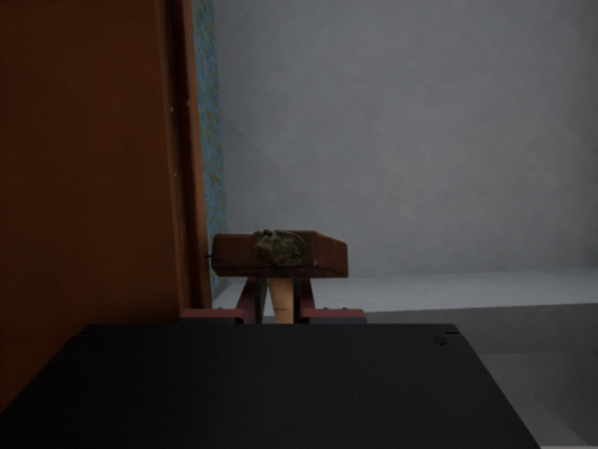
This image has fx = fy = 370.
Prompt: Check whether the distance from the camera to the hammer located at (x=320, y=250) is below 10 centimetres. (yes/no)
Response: No

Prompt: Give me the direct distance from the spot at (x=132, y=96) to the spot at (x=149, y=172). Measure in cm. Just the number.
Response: 3.3

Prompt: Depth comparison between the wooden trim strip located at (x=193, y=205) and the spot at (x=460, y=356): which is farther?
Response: wooden trim strip located at (x=193, y=205)

